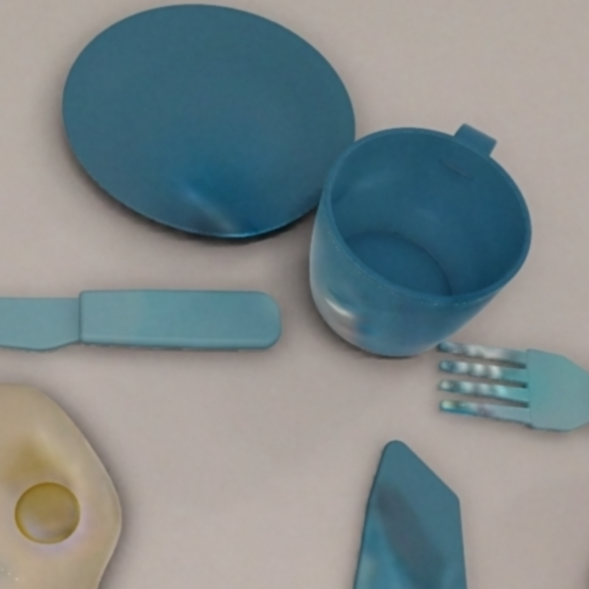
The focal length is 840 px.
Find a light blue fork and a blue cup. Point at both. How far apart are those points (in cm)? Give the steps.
Light blue fork: at (570, 406), depth: about 25.7 cm
Blue cup: at (464, 230), depth: about 26.2 cm
Gap across the image: about 6.3 cm
Depth gap = 26.2 - 25.7 = 0.5 cm
Distance = sqrt(gap across the image^2 + depth gap^2) = sqrt(6.3^2 + 0.5^2) = 6.3 cm
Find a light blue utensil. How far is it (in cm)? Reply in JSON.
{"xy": [246, 316], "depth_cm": 25.5}
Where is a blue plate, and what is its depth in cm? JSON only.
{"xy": [183, 99], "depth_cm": 29.2}
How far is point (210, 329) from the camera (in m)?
0.252
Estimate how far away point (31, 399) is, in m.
0.230
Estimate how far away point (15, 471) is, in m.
0.220
